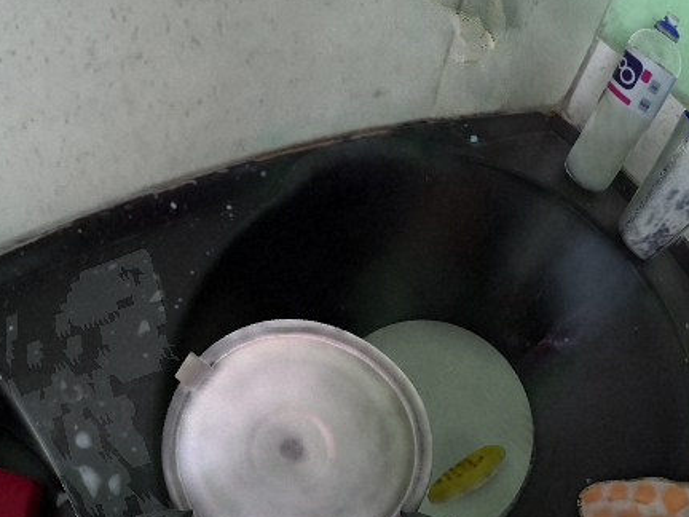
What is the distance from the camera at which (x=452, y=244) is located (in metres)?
0.411

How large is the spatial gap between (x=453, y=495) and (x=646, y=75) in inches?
18.25

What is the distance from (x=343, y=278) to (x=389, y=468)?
10.83 inches

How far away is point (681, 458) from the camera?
20.4 cm

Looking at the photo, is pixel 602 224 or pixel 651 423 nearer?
pixel 651 423

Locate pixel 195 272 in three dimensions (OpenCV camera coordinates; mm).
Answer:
(-104, 9, 240)

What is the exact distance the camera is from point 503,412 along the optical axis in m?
0.368

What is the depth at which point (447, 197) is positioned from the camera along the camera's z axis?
1.267 ft

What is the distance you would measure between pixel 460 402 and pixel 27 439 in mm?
447

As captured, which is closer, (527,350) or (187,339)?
(187,339)

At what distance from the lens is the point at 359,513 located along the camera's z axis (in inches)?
4.09

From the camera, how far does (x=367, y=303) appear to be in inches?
15.83

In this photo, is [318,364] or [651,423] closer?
[318,364]

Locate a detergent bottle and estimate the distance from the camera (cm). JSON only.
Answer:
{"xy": [611, 122], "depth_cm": 29.9}

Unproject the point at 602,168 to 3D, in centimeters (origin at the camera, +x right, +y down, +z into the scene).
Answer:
(29.2, -10.3, 33.5)

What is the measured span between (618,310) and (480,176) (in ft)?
0.728

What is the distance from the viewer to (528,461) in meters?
0.335

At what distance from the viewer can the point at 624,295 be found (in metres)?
0.327
